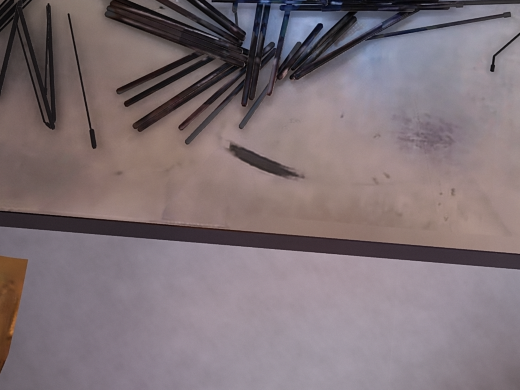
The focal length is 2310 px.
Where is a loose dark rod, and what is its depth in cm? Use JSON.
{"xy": [377, 30], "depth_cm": 161.7}
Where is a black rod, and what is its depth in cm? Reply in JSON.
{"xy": [19, 12], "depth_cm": 161.2}
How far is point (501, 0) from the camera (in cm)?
163.6
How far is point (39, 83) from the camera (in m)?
1.590
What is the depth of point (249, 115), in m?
1.596
